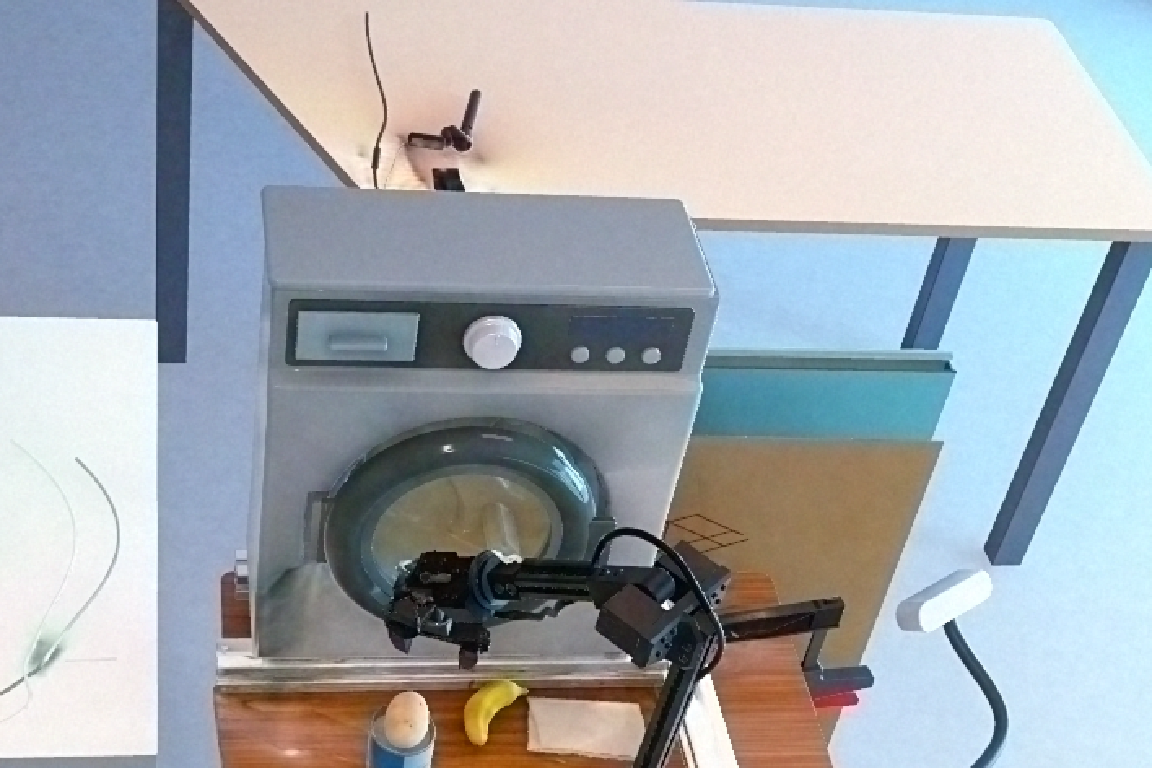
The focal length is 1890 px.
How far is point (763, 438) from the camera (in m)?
2.004
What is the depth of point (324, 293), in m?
1.579
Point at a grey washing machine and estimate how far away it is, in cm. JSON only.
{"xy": [604, 274], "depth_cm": 162.6}
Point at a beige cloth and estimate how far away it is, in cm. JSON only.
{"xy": [602, 721], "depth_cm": 189.8}
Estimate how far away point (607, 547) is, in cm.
177.2
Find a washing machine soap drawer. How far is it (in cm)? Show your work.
Pixel: (340, 337)
Endpoints: (296, 334), (416, 337)
Size in pixels = sqrt((416 - 296)^2 + (337 - 334)^2) = 120 px
Real size ≈ 10.2 cm
Distance from the camera = focal length * real size / size in pixels = 1890 * 10.2 / 120 = 160.7 cm
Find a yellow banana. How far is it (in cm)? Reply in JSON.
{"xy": [480, 708], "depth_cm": 185.9}
